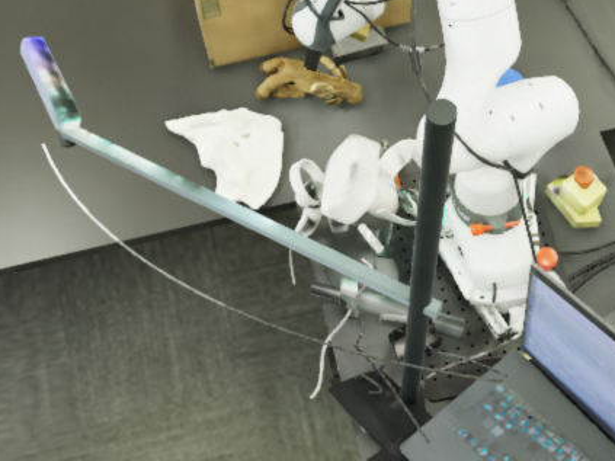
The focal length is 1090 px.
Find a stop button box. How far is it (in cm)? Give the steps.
Pixel: (564, 185)
Opposite edges: (551, 199), (600, 203)
Span in the image = sqrt((600 - 551)^2 + (203 - 199)^2) = 49 px
Physical span ≈ 9.1 cm
Depth = focal length * physical span / span in the image = 1090 * 9.1 / 49 = 202.4 cm
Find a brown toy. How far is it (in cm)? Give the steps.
Pixel: (342, 85)
Opposite edges: (269, 76), (357, 83)
Span in the image = sqrt((357 - 269)^2 + (83 - 76)^2) = 88 px
Physical span ≈ 19.1 cm
Depth = focal length * physical span / span in the image = 1090 * 19.1 / 88 = 236.6 cm
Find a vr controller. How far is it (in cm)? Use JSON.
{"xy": [304, 195], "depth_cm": 190.6}
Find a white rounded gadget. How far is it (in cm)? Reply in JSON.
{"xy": [372, 202], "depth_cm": 183.2}
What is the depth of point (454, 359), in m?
1.904
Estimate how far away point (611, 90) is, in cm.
234.1
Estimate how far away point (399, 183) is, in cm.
206.9
